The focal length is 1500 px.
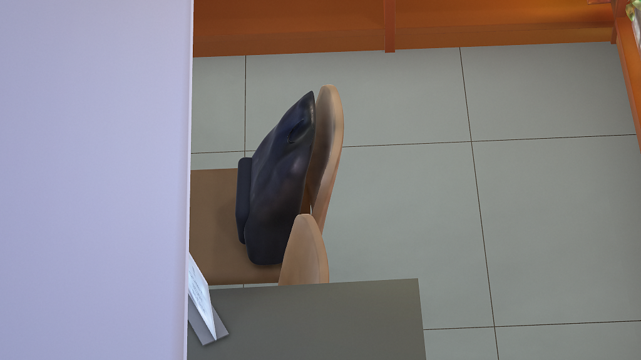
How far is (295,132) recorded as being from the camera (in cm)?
420.4

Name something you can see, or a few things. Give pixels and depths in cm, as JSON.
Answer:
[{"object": "backpack", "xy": [273, 180], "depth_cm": 417.0}]

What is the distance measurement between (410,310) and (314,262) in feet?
1.860

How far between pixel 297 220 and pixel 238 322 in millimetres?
672

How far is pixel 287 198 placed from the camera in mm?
4164

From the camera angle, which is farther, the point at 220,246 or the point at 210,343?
the point at 220,246

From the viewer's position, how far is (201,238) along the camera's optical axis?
4.434m

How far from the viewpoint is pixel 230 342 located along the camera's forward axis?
334.3 centimetres

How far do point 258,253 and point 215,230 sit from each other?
0.704ft

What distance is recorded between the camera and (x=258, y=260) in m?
4.322

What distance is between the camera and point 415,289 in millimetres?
3419

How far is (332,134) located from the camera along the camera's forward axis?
13.689ft

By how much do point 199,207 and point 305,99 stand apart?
0.518 meters

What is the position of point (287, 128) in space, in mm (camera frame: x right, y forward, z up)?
(-93, 4235, 146)

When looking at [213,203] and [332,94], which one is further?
[213,203]

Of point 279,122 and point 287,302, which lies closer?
point 287,302

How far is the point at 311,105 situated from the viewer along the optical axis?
13.843 feet

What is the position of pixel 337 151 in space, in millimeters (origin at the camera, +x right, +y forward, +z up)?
(47, 4091, 78)
